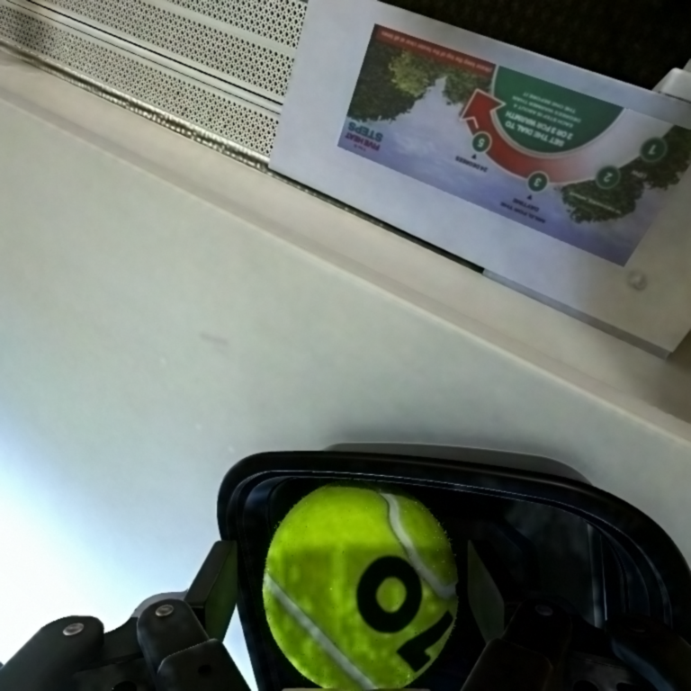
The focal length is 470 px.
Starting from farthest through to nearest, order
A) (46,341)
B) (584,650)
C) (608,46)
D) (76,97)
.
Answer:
(608,46) > (76,97) > (46,341) > (584,650)

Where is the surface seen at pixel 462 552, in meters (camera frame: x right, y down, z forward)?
(0.045, 0.080, 0.181)

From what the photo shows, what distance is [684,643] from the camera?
98 mm

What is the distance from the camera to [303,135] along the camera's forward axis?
34.1cm

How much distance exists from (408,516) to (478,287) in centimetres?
17.5

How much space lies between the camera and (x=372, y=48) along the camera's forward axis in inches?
11.93

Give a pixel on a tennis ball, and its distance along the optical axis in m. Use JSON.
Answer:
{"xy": [329, 611], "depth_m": 0.134}

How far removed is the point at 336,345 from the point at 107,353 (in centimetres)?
13.3

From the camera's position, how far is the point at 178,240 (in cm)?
20.1

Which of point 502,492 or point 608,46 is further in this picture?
point 608,46

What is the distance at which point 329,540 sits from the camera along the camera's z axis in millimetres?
142

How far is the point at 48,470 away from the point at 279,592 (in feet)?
0.761

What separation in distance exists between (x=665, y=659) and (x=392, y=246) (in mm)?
247

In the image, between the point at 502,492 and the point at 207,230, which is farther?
the point at 207,230

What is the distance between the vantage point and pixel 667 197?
0.262 metres

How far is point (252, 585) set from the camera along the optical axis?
0.603 feet

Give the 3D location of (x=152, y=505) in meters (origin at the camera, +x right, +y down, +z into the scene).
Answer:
(-0.109, 0.091, 0.266)

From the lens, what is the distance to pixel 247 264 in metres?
0.189
